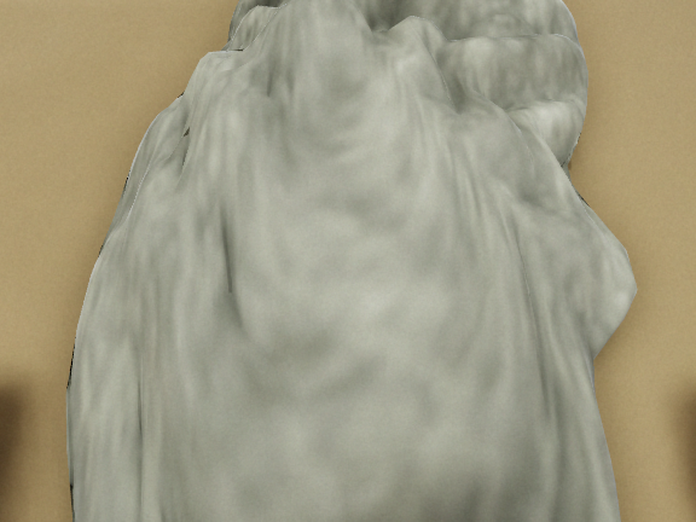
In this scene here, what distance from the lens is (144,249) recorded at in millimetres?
88

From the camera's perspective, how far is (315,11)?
0.360 feet

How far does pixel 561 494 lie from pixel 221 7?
0.362 feet

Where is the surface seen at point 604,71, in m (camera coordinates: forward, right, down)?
(0.135, 0.049, -0.036)

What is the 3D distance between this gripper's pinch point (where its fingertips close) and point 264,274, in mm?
20

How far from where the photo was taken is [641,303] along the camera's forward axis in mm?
109

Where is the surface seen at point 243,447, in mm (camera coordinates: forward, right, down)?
(73, -11, 19)

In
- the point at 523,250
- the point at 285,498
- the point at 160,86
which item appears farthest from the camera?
the point at 160,86

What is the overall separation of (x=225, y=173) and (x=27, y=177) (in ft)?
0.147

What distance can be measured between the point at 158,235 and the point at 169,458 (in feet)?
0.090

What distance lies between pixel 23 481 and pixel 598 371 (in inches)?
3.13

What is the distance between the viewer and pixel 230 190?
0.306ft

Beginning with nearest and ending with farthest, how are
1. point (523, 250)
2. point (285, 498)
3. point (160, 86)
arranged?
1. point (285, 498)
2. point (523, 250)
3. point (160, 86)

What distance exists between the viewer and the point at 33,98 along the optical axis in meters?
0.129

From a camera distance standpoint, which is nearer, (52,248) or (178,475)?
(178,475)

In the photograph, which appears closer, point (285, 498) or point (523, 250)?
point (285, 498)

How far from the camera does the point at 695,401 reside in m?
0.100

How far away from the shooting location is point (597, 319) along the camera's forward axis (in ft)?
0.323

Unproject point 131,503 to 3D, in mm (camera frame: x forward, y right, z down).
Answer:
(78, -23, 26)

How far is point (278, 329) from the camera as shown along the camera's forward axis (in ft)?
0.276

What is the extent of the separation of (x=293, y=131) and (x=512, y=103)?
3.7cm

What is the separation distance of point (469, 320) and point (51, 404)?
0.058 metres

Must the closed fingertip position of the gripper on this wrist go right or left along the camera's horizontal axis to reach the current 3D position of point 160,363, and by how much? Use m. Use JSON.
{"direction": "left", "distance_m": 0.019}

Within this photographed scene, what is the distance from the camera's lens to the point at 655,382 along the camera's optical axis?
10.2cm

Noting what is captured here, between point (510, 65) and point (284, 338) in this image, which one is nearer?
point (284, 338)

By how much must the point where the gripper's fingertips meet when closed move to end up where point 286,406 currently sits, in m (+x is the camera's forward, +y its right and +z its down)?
(0.003, -0.004, 0.004)
